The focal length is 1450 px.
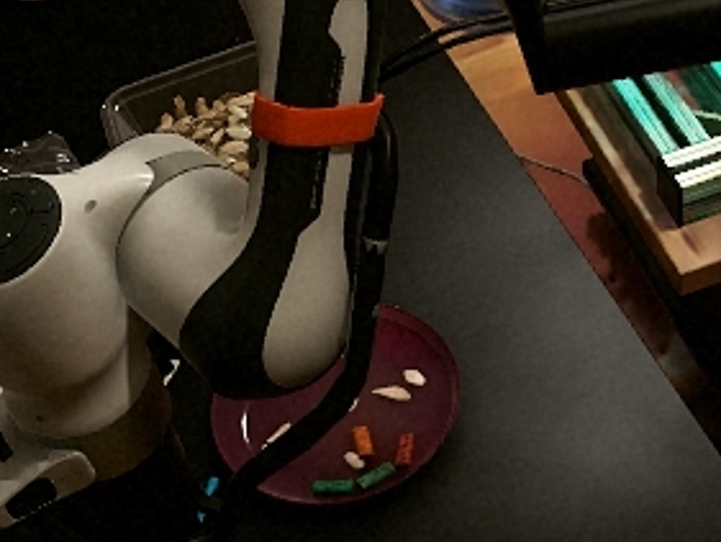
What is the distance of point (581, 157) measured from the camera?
87.52 inches

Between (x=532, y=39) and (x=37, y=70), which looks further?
(x=37, y=70)

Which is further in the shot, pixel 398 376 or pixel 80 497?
pixel 398 376

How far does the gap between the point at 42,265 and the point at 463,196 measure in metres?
0.557

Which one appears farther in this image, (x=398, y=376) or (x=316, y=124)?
(x=398, y=376)

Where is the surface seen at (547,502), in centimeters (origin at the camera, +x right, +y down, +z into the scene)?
(13.0, 16.0, 100.8)

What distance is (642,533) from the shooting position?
979mm

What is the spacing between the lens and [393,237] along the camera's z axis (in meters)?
1.203

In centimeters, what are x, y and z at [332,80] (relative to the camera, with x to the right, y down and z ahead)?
(-1.4, -9.1, 70.4)

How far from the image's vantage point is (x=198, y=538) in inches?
32.50

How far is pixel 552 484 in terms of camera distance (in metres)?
1.017

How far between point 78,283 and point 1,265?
4.1 cm

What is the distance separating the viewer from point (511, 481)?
1024 mm

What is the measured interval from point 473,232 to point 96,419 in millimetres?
471

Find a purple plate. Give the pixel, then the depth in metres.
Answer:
[401,340], 1.120 metres

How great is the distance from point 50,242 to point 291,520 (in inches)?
14.86

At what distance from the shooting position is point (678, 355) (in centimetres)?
194.4

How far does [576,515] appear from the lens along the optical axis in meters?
0.997
